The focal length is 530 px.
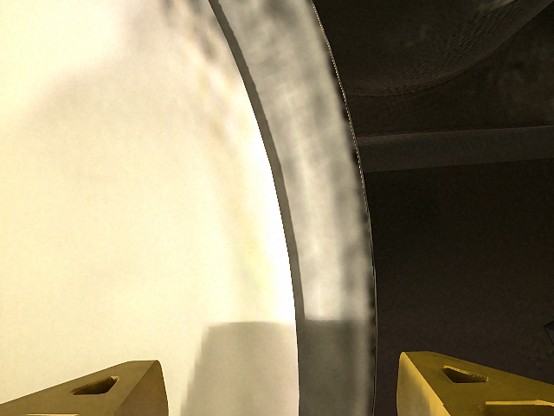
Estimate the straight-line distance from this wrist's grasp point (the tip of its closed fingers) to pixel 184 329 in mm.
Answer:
27

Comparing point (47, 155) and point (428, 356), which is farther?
point (47, 155)

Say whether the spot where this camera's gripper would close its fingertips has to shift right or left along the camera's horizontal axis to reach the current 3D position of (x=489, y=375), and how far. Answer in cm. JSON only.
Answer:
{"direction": "right", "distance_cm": 3.0}

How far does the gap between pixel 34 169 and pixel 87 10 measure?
36 mm

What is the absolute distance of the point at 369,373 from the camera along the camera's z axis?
0.363 ft

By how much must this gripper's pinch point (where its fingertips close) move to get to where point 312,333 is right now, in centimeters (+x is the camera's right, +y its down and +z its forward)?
(0.7, -0.4, 1.8)

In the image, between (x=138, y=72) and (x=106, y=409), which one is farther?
(x=138, y=72)

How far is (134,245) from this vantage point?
11.3 cm

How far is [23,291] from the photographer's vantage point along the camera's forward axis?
0.115 metres

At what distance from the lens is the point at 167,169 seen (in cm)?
11.3

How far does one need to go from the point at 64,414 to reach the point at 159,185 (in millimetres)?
53

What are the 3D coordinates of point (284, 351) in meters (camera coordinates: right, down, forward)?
(0.002, 0.029, 0.109)

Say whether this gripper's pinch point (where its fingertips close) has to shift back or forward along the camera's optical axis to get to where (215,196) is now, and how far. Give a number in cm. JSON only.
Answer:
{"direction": "forward", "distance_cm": 1.7}

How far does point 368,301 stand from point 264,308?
0.022 meters

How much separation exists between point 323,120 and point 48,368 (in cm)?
7.9

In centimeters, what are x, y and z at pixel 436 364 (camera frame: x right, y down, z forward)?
(2.5, 2.4, 8.2)

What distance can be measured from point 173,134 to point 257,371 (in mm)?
52

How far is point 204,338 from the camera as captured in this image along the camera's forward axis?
11.1 centimetres

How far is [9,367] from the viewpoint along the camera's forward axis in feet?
0.378

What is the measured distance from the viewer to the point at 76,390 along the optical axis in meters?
0.079

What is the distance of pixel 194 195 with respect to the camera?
11.2 centimetres

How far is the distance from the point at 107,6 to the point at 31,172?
0.040m

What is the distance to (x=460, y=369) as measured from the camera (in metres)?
0.080

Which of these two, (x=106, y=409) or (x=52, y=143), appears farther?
(x=52, y=143)

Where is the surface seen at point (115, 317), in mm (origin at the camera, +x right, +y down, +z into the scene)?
(-34, 23, 113)
